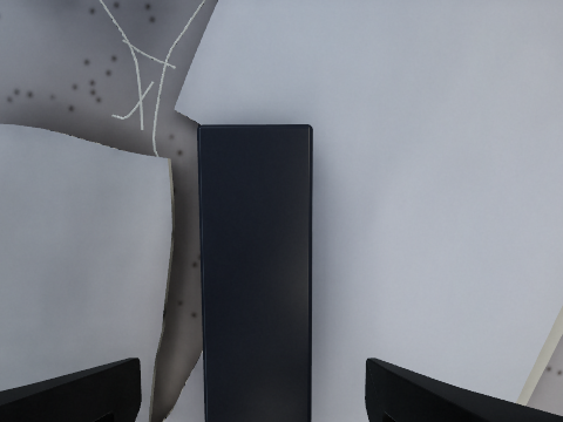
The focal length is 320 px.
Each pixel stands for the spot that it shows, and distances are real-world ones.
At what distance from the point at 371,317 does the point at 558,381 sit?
87mm

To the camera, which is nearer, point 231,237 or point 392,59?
point 231,237

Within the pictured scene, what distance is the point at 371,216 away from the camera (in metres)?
0.121

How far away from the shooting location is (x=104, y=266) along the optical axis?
0.397 ft

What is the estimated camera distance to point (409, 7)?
0.114m

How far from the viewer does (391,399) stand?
0.227 feet

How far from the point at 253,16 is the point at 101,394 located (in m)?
0.123

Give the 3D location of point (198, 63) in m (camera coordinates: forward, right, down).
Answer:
(0.115, -0.030, -0.054)

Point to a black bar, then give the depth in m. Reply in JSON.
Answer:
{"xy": [245, 367], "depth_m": 0.098}

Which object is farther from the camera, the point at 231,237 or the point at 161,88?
the point at 161,88

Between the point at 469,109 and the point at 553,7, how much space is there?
0.148 ft

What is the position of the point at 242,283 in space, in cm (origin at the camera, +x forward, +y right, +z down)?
(9.6, -1.2, 2.2)

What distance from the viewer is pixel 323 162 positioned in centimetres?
11.9

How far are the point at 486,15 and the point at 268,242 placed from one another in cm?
11.3

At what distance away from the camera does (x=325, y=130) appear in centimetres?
11.8

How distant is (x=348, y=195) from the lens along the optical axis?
0.394ft

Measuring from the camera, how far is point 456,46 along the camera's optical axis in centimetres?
11.6
